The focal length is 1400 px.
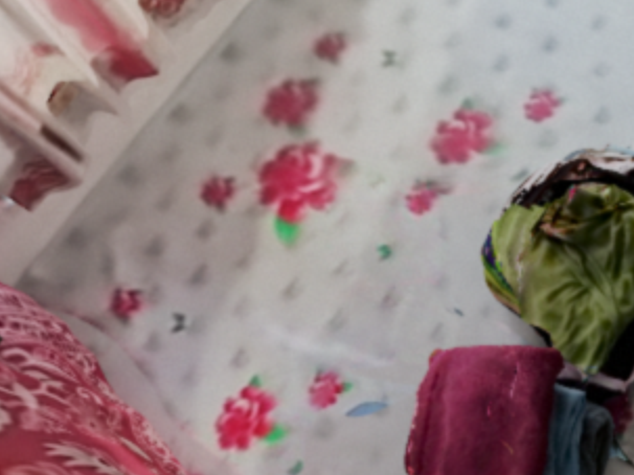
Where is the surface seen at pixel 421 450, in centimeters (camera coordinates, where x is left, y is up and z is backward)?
(-16.6, -33.6, -221.0)

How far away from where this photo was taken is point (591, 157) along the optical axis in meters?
2.378

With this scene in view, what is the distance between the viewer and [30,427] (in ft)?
7.319

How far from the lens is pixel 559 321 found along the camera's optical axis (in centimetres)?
224.1

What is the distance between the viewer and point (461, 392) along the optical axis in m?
2.211

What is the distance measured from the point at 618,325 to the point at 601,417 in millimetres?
148

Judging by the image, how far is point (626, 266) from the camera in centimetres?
221.8

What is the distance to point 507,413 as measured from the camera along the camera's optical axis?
2.150m

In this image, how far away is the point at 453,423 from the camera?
2.202 metres

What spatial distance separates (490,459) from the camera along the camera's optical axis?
2.142 meters

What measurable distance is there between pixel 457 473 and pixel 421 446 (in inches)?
2.91

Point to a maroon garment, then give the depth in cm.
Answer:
[461, 430], 219.0 cm

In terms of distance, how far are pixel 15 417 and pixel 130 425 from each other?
0.341 m

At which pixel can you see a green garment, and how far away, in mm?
(580, 254), 2244 mm

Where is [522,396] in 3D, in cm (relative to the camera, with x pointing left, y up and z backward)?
(-31.6, -24.5, -214.4)
